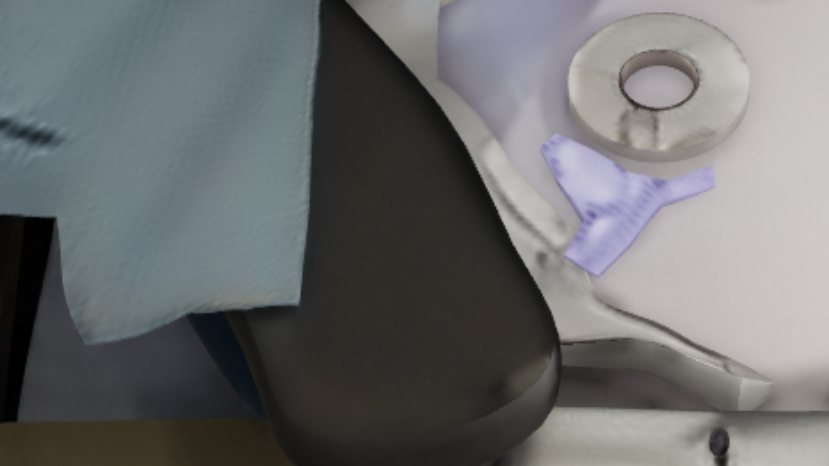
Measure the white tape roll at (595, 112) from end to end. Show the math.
True size ≈ 9.2 cm
Edges: (567, 88), (748, 88)
Apparent size = 748 − 567 = 181 px
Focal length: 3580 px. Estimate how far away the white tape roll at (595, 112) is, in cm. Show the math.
Depth = focal length × true size ÷ apparent size = 3580 × 9.2 ÷ 181 = 182.0 cm
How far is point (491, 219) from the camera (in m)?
1.59
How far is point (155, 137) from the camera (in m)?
1.61
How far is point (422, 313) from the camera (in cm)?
155.5
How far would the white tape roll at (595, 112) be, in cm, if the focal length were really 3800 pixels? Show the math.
Depth = focal length × true size ÷ apparent size = 3800 × 9.2 ÷ 181 = 193.1 cm
